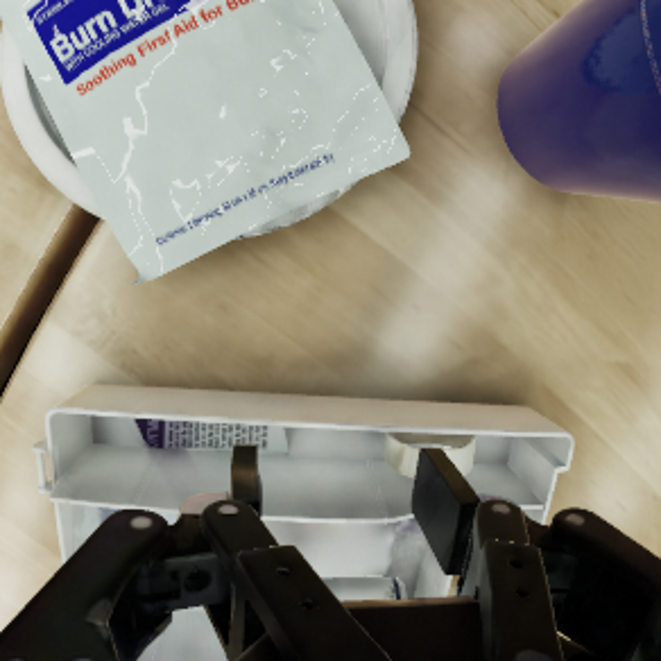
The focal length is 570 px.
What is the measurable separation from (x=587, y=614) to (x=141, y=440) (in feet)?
0.611

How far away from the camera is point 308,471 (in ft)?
0.735

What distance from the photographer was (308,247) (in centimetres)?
22.4

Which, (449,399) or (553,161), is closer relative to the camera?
(553,161)

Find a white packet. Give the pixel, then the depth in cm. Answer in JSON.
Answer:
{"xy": [175, 19], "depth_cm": 16.9}

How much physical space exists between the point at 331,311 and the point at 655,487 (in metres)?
0.195

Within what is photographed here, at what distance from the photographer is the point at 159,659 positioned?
0.213 metres

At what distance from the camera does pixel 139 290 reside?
0.221 metres

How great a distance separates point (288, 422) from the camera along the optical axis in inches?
7.65

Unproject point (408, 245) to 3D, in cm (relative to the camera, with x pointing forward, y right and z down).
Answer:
(22.6, 3.2, -3.4)

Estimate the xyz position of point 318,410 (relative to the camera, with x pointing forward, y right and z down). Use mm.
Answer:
(211, -5, 30)

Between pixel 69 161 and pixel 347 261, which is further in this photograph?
pixel 347 261

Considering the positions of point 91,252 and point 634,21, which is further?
point 91,252

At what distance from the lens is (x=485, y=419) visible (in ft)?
0.704

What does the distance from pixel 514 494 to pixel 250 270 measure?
0.459 feet

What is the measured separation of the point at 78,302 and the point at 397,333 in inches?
5.24

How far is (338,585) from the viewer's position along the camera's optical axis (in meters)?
0.233

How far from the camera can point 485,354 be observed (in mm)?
238
